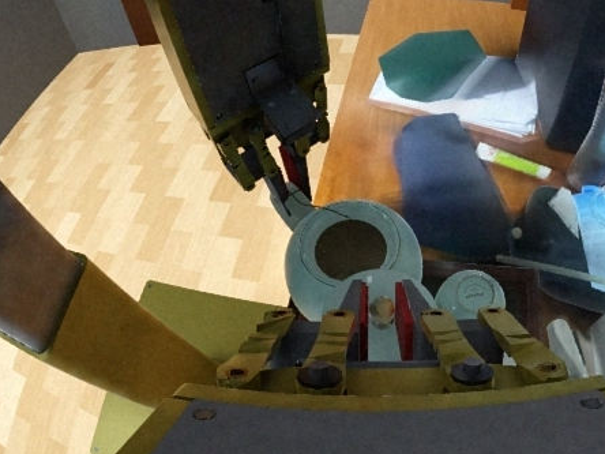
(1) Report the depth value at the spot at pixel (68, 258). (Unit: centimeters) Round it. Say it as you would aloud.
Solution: Forty-two centimetres.
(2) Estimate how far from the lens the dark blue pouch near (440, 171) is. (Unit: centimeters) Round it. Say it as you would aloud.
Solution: Forty-six centimetres.
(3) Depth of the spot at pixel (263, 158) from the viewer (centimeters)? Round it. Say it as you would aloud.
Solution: Twenty-eight centimetres.
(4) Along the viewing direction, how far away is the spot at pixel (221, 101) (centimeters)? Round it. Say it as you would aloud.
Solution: Twenty-two centimetres.
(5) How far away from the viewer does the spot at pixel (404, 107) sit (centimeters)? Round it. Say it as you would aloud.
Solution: Fifty-five centimetres.
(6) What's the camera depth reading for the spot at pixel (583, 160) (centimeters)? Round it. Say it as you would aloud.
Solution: Thirty-nine centimetres.
